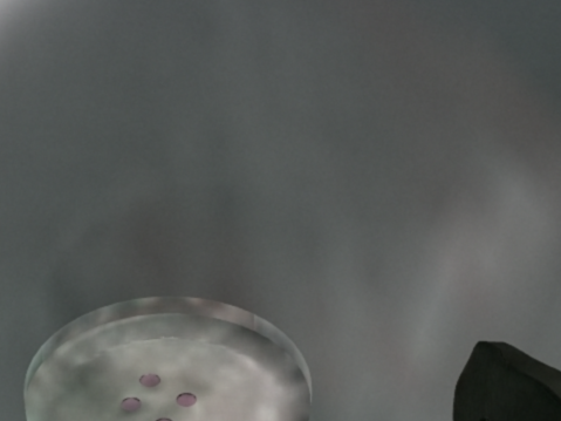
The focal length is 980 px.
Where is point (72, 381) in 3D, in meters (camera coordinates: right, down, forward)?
(-0.032, 0.026, 0.146)

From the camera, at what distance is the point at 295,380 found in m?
0.149

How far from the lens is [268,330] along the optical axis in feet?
0.475

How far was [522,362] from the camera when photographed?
13.6 centimetres

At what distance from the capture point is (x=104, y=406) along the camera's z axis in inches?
5.98

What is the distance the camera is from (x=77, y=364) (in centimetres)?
14.2

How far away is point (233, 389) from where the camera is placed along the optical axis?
0.499 feet

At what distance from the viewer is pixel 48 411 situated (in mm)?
148

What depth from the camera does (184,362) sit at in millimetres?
147
